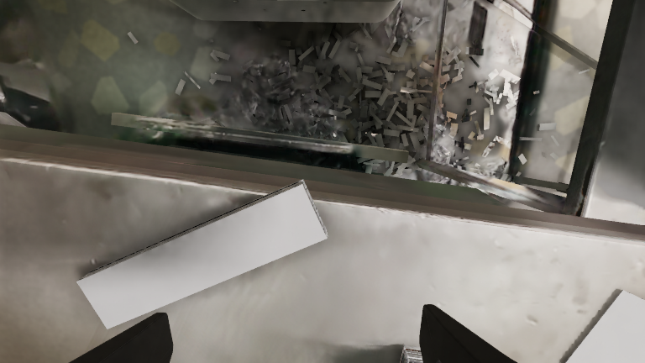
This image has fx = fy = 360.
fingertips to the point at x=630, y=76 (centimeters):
43
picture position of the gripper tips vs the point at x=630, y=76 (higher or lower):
lower
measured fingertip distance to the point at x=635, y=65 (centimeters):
43
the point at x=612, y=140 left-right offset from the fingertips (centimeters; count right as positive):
31
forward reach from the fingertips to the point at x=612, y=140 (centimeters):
28
